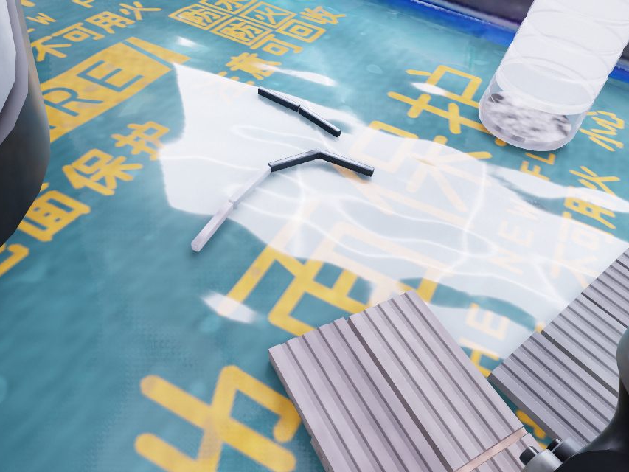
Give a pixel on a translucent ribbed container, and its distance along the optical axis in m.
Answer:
(561, 66), 0.363 m

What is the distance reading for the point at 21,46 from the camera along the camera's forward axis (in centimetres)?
28.1

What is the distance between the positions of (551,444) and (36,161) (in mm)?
262

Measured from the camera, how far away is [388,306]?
0.287m

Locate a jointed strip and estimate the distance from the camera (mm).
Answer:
(279, 166), 377 mm

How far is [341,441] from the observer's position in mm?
232

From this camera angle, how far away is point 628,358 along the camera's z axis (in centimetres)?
11.9

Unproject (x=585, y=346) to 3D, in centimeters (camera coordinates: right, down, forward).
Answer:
(16.2, 6.6, 28.9)

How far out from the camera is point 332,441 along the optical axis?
231 millimetres

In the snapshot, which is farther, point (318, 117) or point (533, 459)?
point (318, 117)

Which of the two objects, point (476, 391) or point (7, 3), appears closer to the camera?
point (476, 391)

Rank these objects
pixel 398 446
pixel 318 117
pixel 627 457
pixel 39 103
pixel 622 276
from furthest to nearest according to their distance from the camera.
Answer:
1. pixel 318 117
2. pixel 622 276
3. pixel 39 103
4. pixel 398 446
5. pixel 627 457

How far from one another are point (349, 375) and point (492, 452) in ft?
0.256

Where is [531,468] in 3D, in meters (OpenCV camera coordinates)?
(0.055, 0.059, 0.124)

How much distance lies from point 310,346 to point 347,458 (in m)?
0.059

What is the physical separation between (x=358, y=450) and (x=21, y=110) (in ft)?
0.747

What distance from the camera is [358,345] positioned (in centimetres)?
26.7

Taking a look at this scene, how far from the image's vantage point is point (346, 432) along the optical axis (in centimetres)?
23.4

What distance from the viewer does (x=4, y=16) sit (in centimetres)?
26.4
